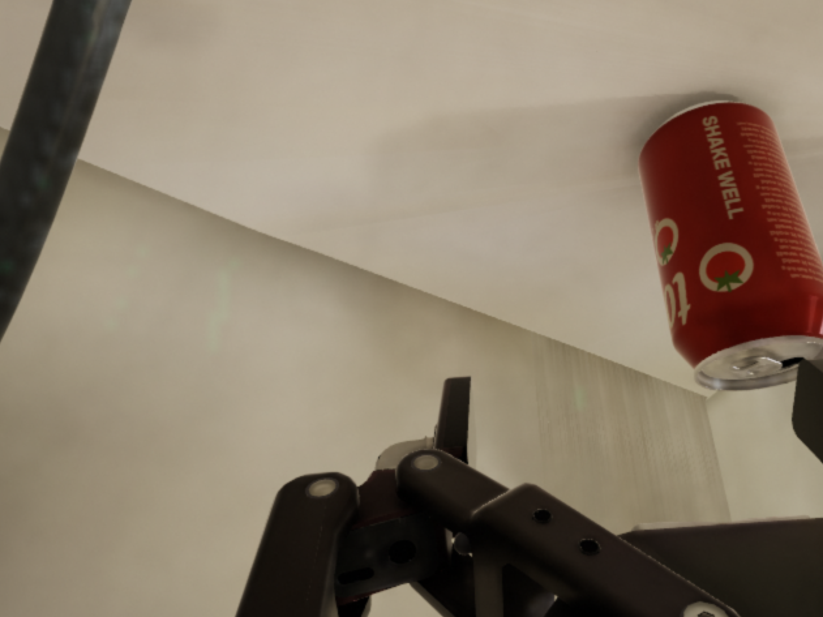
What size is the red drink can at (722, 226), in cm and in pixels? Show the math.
Physical size ≈ 13.0 cm
Edge pixels: (683, 109), (775, 385)
Size in pixels = √((775 - 683)² + (385 - 109)²) = 291 px
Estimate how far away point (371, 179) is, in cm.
31.7
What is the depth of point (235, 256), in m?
0.351
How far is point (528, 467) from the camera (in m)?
0.448
